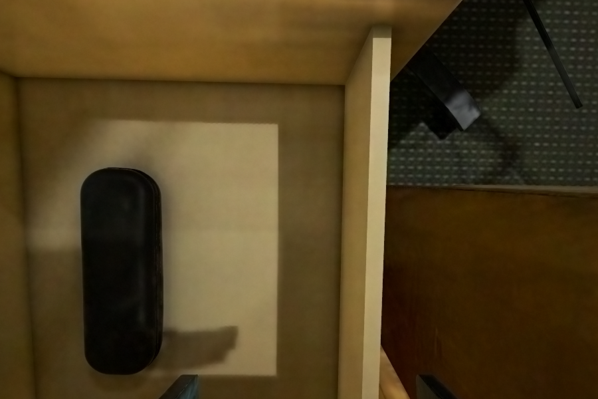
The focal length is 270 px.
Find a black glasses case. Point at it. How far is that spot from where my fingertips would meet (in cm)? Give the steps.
Where the fingertips would meet: at (307, 383), depth ≈ 11.8 cm
Black glasses case: at (110, 232), depth ≈ 22.1 cm
Ahead = object depth − fingertip depth = 22.1 − 11.8 = 10.3 cm
Right of the fingertips ≈ -16.0 cm
Down from the fingertips ≈ -5.7 cm
Straight-line distance = √(ahead² + right² + down²) = √(10.3² + (-16.0)² + (-5.7)²) = 19.9 cm
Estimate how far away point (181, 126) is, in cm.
25.4
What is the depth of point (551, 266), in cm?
17.8
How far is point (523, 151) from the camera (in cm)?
80.9
